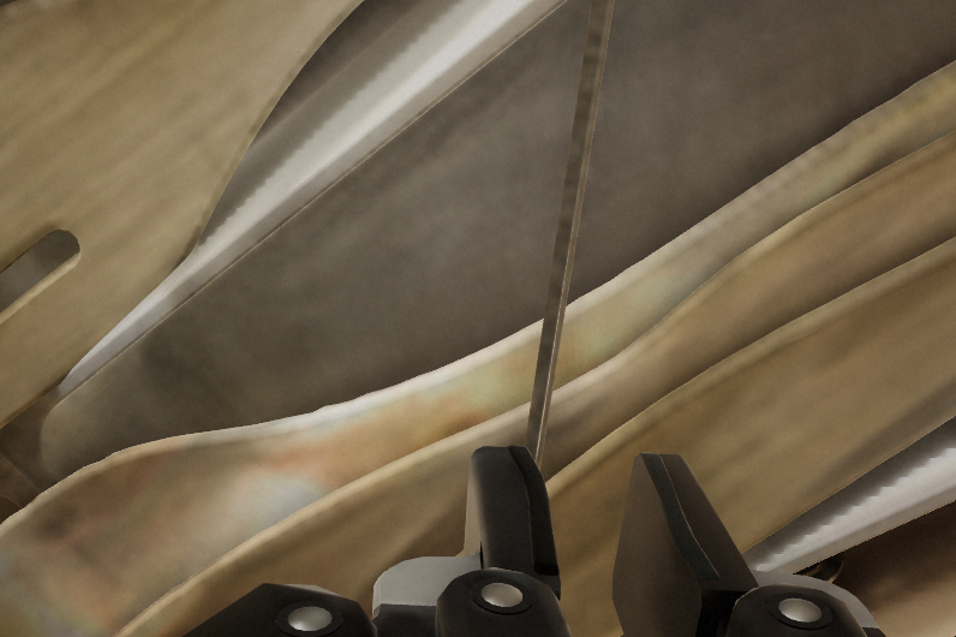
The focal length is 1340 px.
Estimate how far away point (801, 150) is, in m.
0.23
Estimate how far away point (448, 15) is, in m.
0.20
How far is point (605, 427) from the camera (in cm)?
21.6
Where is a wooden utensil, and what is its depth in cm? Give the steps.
Location: (178, 65)
Edge pixels: (18, 0), (200, 236)
Apparent size = √((200 − 18)² + (236 − 0)²) = 298 px
Real size ≈ 4.5 cm
Depth = focal length × real size ÷ apparent size = 1340 × 4.5 ÷ 298 = 20.2 cm
